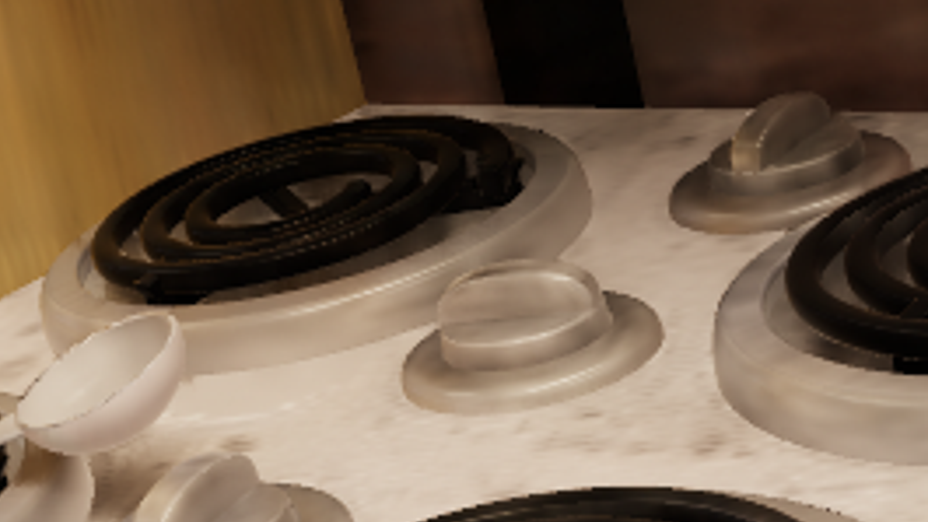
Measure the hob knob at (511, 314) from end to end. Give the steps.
Real size: about 3.4 cm
Edges: (441, 329), (601, 297)
Apparent size = sqrt((601 - 441)^2 + (329 - 297)^2) = 163 px
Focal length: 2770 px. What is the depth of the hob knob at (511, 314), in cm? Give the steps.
Depth = focal length * real size / apparent size = 2770 * 3.4 / 163 = 57.8 cm
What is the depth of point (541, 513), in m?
0.463
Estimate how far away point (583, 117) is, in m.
0.729
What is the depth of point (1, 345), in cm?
67.6
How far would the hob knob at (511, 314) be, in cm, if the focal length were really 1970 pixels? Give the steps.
Depth = focal length * real size / apparent size = 1970 * 3.4 / 163 = 41.1 cm
